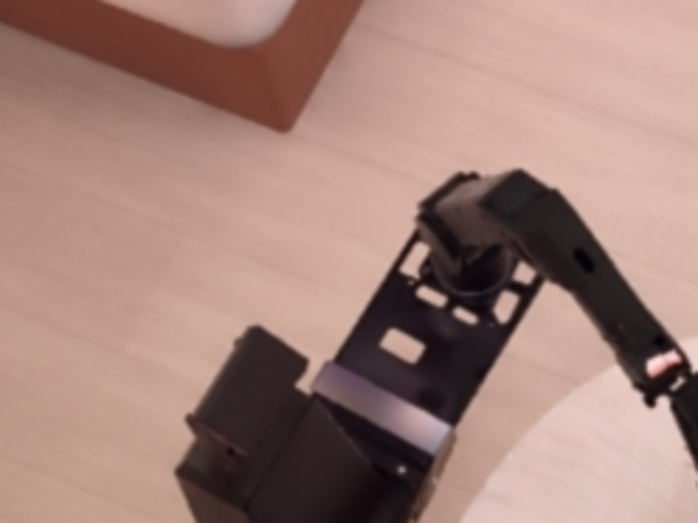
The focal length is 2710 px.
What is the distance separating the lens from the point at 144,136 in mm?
3900

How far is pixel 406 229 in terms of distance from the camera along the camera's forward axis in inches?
148.78

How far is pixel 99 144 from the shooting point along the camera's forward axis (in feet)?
12.811

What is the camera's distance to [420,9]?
3921 mm

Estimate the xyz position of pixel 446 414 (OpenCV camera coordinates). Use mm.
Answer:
(103, 163, 2878)

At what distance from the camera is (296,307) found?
12.316 feet

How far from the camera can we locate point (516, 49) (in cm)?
387.1

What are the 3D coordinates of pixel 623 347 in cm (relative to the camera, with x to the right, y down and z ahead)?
(24.7, 7.8, 243.0)

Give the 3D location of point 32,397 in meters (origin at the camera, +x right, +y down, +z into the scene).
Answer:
(-0.430, 0.186, 3.757)

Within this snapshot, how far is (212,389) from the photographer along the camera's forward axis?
2.336 metres

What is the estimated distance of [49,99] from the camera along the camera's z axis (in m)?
3.947

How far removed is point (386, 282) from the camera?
2.938m
